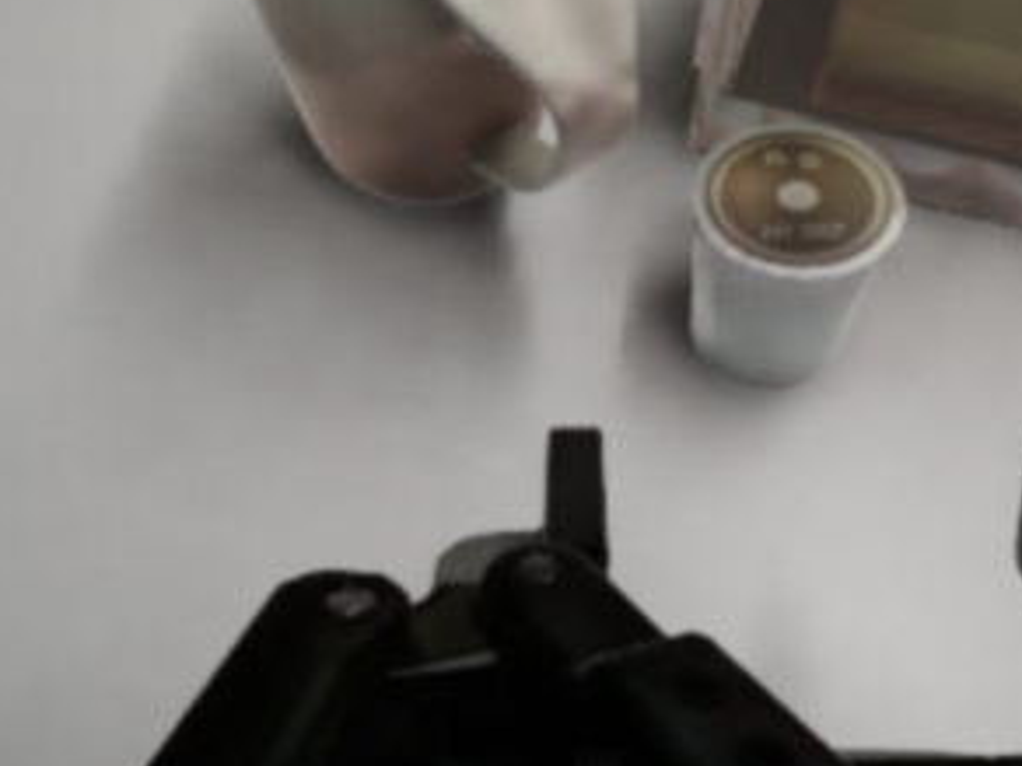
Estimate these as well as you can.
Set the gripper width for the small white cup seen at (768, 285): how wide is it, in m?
roughly 0.041 metres
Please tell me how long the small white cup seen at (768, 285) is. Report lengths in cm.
roughly 6.0 centimetres
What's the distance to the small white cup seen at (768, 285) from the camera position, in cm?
roughly 24.6 centimetres
